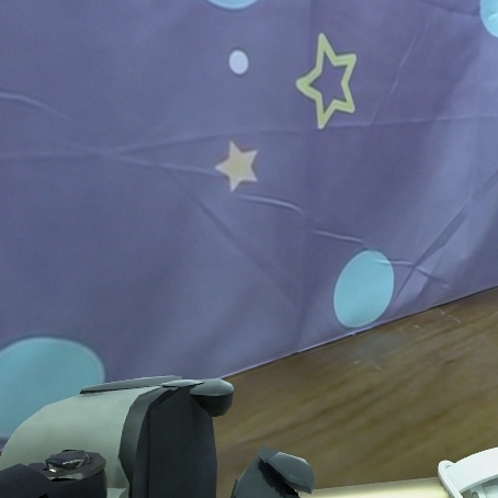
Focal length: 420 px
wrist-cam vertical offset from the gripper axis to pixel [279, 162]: 16.3 cm up.
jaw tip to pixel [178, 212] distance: 23.9 cm.
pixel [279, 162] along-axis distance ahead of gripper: 22.1 cm.
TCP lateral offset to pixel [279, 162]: 1.4 cm to the right.
